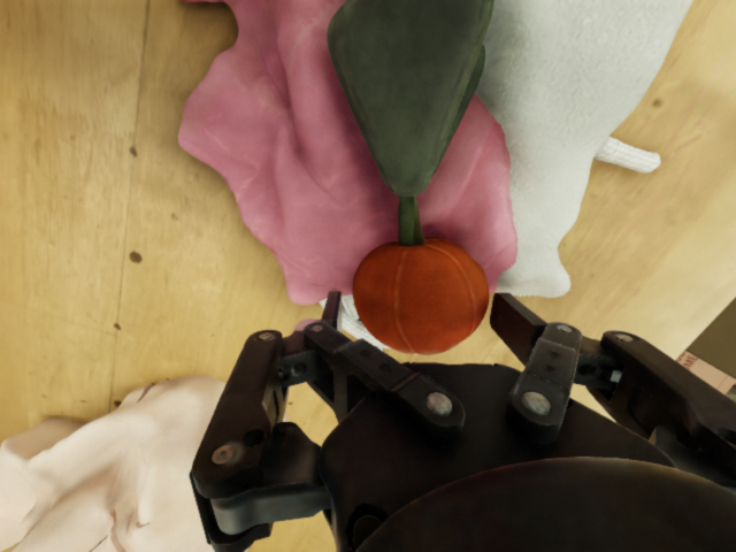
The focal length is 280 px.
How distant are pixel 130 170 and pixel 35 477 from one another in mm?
252

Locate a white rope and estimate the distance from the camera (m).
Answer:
(616,155), 0.178 m

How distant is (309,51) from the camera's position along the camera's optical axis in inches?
5.10

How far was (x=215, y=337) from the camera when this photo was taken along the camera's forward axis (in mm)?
236

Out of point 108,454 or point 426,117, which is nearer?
point 426,117

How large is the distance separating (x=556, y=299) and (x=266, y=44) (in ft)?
0.852

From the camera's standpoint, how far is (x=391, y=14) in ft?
0.350

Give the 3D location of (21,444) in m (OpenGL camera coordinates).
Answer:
(-0.304, -0.147, -0.235)

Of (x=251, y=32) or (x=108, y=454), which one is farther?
(x=108, y=454)

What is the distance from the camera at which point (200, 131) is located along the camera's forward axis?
6.48 inches

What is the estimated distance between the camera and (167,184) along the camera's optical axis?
19.2 cm

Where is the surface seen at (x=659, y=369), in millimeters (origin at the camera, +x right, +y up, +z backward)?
(93, -30, -93)

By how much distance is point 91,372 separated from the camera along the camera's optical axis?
0.248 metres

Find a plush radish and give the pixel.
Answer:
[389,96]

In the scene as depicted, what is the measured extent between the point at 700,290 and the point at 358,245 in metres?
0.267

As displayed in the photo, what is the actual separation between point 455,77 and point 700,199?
0.705 feet

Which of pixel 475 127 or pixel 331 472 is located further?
pixel 475 127

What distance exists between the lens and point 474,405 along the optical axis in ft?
0.263

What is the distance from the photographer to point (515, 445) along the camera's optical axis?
2.71 inches
